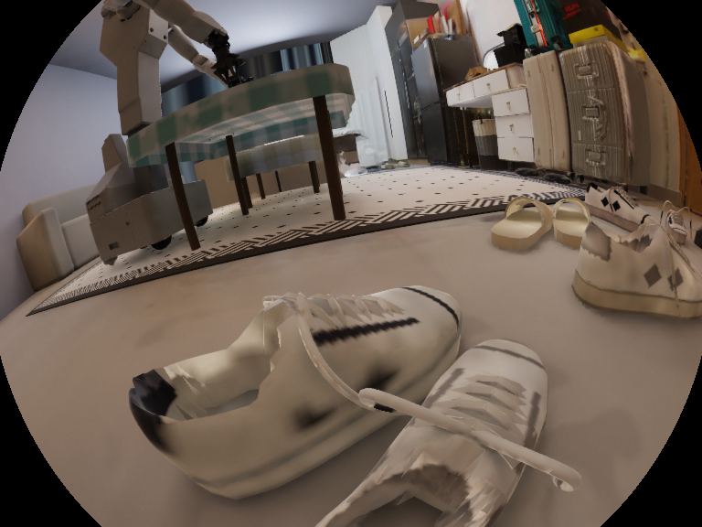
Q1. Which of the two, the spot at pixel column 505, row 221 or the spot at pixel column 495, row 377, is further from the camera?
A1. spot at pixel column 505, row 221

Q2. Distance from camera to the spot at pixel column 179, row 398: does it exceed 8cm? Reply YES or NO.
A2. YES.

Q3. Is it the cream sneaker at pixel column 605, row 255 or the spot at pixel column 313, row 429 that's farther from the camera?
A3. cream sneaker at pixel column 605, row 255

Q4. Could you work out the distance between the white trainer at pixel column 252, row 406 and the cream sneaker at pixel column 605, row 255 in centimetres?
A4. 34.1

